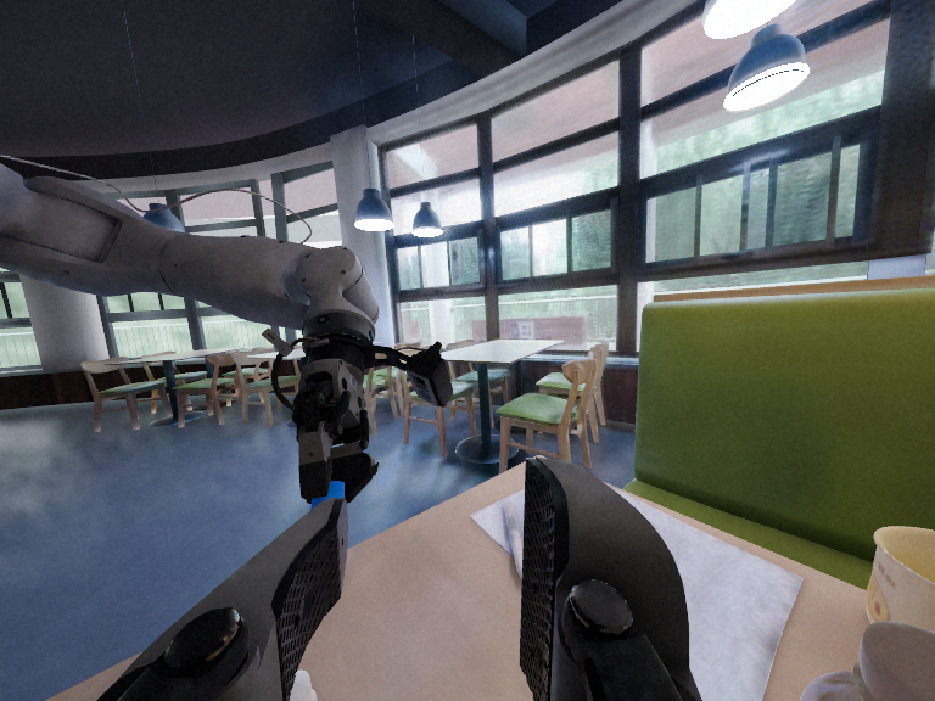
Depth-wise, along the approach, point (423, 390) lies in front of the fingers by 22.2cm.
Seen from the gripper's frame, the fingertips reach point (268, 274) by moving 22.3cm left, 10.0cm up and 27.1cm forward.
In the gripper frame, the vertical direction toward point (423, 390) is down.
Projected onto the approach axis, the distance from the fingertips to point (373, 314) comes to 32.6cm.
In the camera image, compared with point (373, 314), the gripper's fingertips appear lower.
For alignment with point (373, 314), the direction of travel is left.
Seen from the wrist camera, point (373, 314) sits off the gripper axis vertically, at 5.1cm up.
